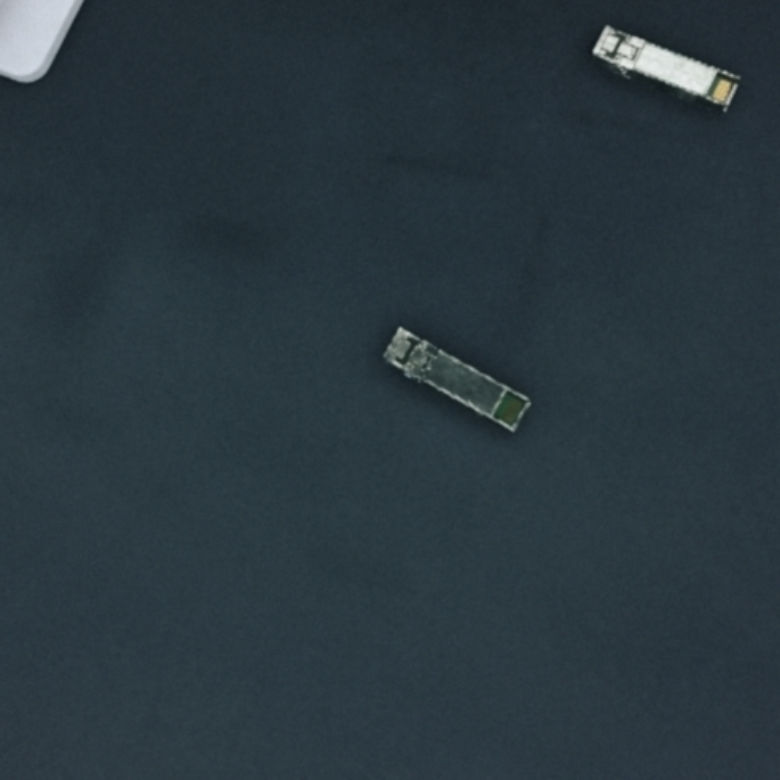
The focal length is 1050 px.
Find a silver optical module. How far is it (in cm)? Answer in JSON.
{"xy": [648, 67], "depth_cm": 41.9}
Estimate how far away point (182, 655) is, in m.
0.395
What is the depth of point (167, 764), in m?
0.387
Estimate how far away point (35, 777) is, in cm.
39.1
